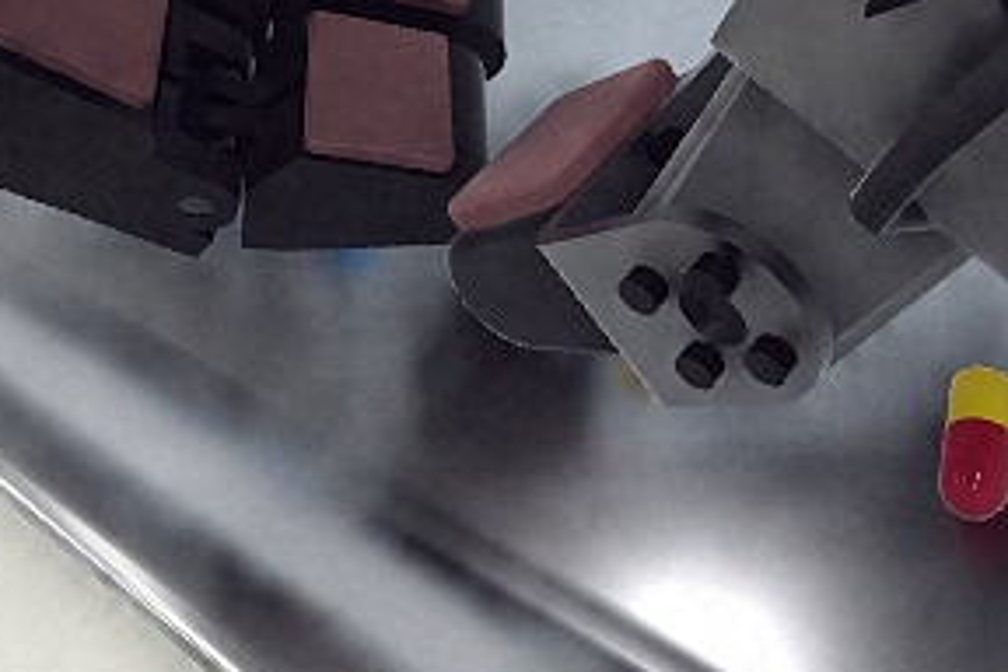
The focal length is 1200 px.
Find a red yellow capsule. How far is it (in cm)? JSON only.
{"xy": [978, 414], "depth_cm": 13.4}
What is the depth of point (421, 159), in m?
0.152
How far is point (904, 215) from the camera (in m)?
0.067
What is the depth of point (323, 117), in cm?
15.0
